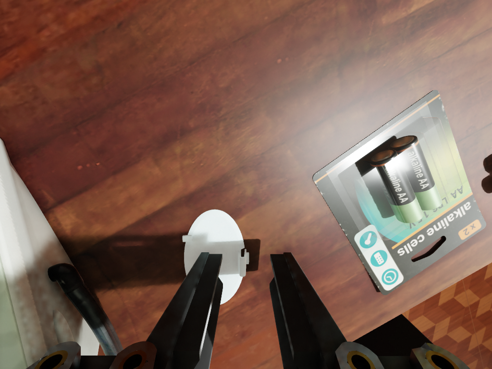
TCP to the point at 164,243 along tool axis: 1.0cm
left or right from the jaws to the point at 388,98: right
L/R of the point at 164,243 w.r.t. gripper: left
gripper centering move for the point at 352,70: right 6.0cm, up 11.3cm
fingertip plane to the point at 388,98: 2.2cm
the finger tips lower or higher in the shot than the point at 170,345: higher
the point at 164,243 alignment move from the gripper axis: left 5.0cm, up 1.3cm
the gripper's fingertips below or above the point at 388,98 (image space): below
